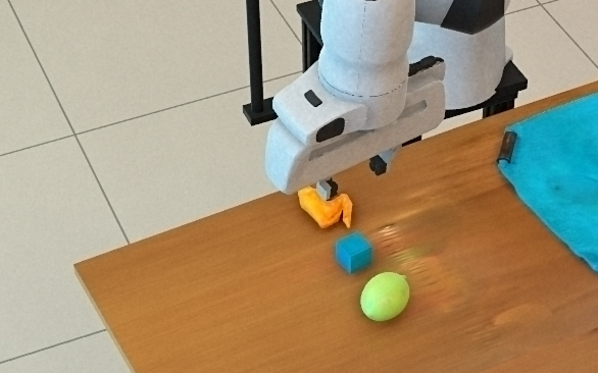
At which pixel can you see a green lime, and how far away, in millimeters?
(394, 286), 1692 millimeters

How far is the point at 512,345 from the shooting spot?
168.7 cm

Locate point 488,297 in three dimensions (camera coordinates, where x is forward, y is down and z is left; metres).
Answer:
(1.739, 0.118, -0.202)

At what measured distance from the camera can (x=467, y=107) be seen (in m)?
2.045

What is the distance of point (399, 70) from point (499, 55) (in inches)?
20.25

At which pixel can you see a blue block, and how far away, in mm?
(357, 255), 1753 mm

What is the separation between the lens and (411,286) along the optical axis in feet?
5.748

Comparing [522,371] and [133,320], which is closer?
[522,371]

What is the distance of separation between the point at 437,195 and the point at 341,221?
118 mm

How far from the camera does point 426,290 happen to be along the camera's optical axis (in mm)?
1747

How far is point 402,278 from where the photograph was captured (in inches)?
67.23

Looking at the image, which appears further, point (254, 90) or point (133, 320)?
point (254, 90)

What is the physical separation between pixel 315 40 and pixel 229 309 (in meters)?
0.594

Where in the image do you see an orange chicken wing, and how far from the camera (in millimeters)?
(324, 208), 1818 millimeters

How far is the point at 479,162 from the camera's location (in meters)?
1.897

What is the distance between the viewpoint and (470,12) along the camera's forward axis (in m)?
1.557

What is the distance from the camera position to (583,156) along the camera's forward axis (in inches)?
74.73

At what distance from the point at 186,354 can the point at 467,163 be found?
16.78 inches

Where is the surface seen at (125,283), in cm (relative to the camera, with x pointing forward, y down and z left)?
(176.3, 10.5, 18.8)

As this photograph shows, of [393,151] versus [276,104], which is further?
[393,151]
